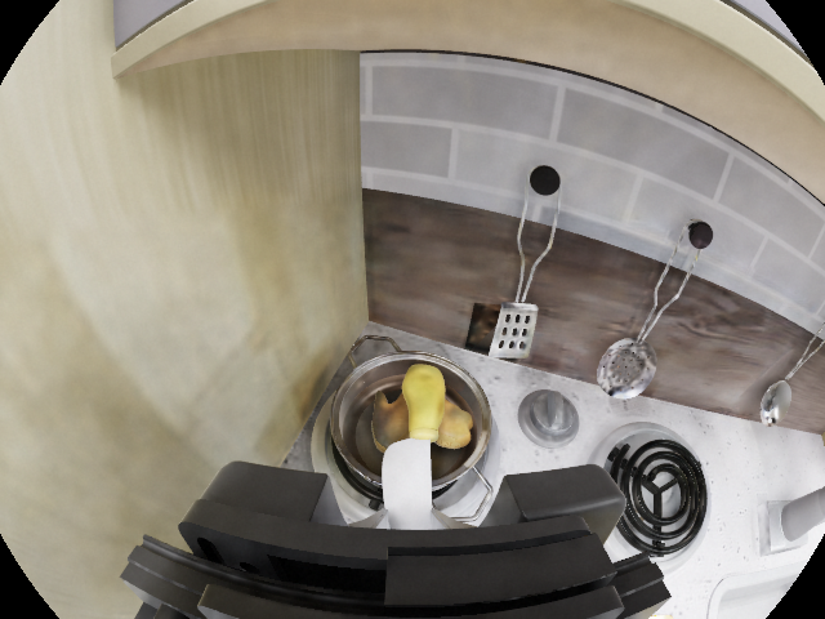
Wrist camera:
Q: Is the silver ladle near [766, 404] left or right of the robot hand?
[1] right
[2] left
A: 1
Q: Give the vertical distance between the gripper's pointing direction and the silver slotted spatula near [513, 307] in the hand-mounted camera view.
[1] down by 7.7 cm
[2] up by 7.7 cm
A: 2
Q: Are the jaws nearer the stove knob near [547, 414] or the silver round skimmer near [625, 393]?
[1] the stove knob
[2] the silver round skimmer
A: 1
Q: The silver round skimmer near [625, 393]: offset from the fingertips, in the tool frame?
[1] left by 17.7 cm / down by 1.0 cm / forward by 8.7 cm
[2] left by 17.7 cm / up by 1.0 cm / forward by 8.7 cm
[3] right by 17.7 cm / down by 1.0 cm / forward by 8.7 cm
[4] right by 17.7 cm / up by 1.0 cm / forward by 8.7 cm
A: 4
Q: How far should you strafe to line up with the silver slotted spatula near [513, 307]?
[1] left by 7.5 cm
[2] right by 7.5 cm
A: 2
